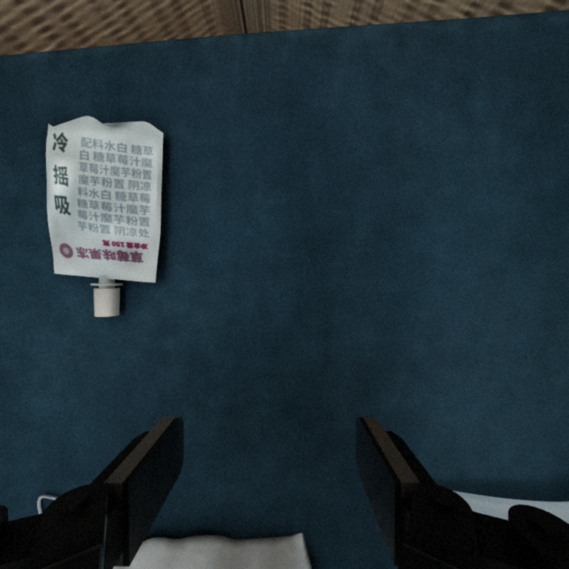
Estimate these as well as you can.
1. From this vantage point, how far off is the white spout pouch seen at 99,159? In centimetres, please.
~18.4 cm
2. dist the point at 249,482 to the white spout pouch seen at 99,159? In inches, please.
~10.3 in
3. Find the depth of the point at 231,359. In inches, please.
~8.2 in
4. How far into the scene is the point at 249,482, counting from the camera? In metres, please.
~0.210 m
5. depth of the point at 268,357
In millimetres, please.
~208 mm
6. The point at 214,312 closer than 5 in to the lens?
No
